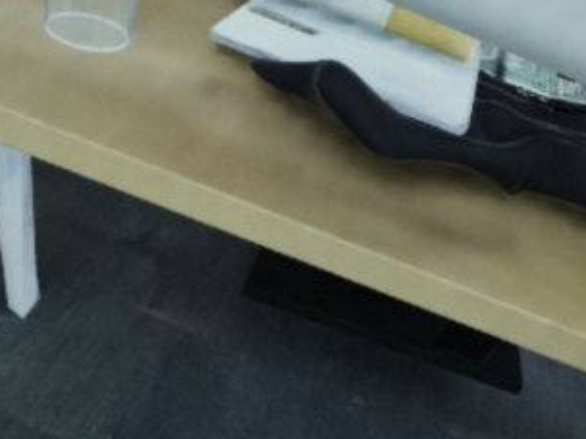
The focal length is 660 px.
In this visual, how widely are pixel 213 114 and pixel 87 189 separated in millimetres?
1074

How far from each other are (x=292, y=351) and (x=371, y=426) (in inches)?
7.80

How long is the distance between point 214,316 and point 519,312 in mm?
939

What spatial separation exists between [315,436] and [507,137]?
74.8 centimetres

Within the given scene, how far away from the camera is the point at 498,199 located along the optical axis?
45.0 cm

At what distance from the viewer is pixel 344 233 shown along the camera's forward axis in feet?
1.203

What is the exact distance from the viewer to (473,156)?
1.333 ft

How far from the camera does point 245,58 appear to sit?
50.6cm

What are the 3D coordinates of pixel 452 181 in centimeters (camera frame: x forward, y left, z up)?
(45.0, -11.0, 2.6)

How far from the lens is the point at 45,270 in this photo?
4.013 ft

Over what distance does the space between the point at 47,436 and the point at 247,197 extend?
30.19 inches

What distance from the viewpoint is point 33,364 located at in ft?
3.496

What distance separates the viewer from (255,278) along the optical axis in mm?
1218

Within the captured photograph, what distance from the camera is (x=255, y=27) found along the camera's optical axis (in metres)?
0.507

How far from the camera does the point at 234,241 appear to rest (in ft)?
4.705

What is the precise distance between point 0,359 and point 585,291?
0.931m

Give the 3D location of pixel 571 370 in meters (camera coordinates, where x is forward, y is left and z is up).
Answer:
(1.417, -0.610, -0.330)

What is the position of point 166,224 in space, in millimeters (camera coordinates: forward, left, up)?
(1416, 263, -10)
